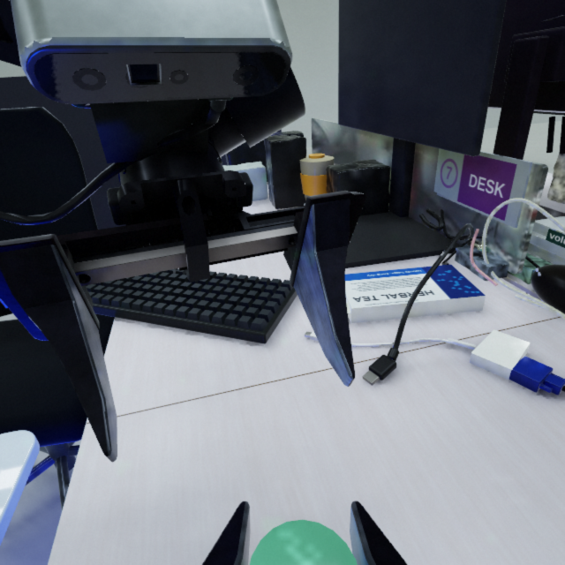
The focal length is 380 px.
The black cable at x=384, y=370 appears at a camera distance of 40.9 cm.
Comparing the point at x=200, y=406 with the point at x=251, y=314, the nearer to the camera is the point at x=200, y=406.
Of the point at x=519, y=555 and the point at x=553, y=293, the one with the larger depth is the point at x=553, y=293.
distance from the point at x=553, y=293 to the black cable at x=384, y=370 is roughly 27.3 cm
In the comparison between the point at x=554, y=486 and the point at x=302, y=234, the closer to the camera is the point at x=302, y=234.
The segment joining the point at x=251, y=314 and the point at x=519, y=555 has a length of 34.9 cm.
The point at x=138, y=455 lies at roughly 34.7 cm from the camera.
